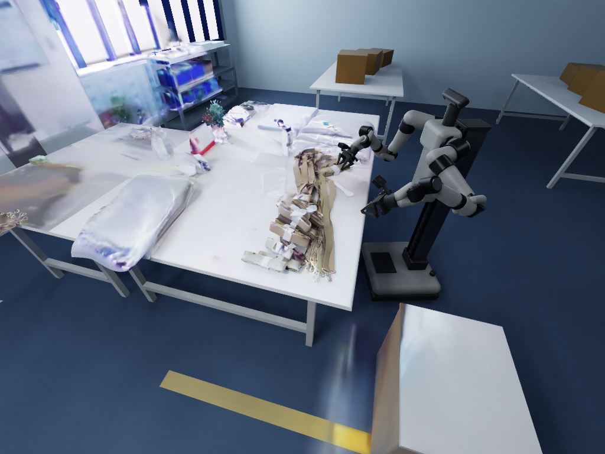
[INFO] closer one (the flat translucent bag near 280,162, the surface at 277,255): The surface at 277,255
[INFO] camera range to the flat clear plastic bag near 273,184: 162 cm
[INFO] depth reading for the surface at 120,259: 104 cm
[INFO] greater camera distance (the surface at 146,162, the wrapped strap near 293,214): The surface at 146,162
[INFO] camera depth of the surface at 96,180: 164 cm
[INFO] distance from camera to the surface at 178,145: 204 cm
